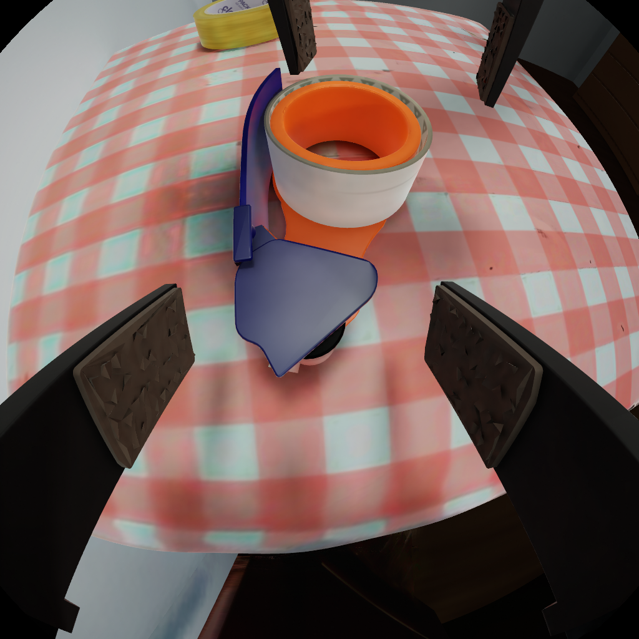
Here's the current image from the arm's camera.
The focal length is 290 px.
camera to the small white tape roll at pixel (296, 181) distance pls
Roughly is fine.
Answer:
12 centimetres
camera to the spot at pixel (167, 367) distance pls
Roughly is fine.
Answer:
7 centimetres
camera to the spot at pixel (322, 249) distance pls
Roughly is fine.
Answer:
9 centimetres
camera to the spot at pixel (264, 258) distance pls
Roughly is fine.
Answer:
9 centimetres
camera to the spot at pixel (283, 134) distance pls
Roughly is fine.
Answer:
11 centimetres
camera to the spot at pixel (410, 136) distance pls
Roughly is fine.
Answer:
11 centimetres
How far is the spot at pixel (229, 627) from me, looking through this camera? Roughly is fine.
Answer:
16 centimetres
